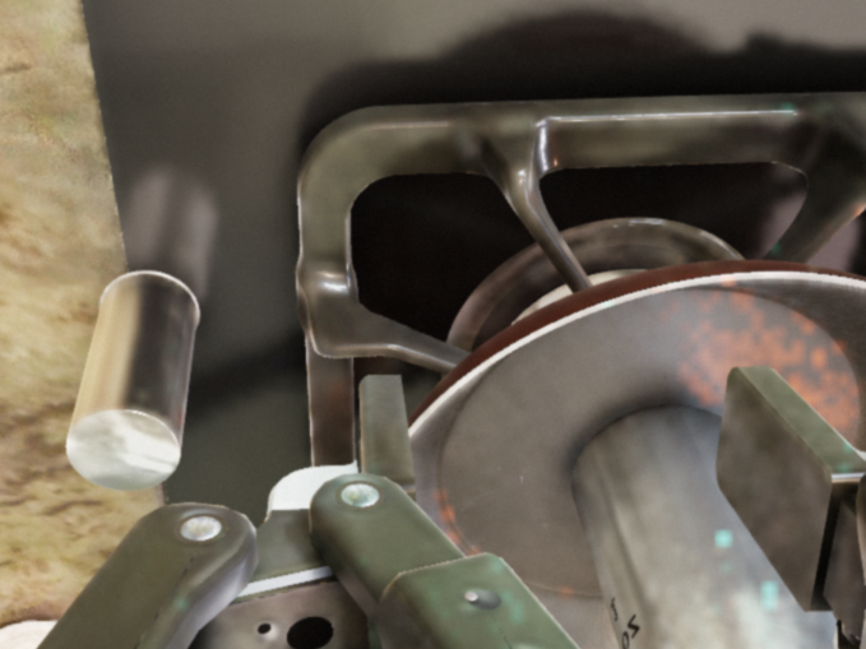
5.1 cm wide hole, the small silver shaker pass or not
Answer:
yes
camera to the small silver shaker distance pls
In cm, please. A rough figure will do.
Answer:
Maybe 32 cm.
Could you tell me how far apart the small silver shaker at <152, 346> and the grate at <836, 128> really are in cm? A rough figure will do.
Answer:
I'd say 22 cm.
